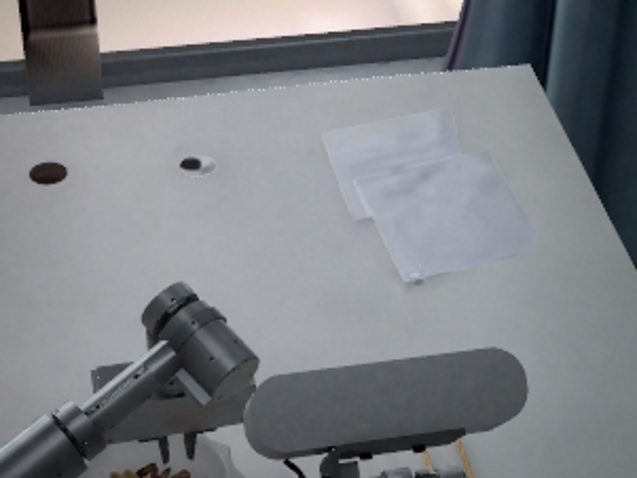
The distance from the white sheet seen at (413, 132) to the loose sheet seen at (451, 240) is 0.23 metres.
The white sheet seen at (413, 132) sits 2.35 metres from the camera.
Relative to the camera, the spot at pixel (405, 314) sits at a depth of 2.06 metres.
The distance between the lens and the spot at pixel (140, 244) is 2.16 metres.
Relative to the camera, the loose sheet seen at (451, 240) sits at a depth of 2.17 metres.
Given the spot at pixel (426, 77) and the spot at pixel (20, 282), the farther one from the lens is the spot at pixel (426, 77).
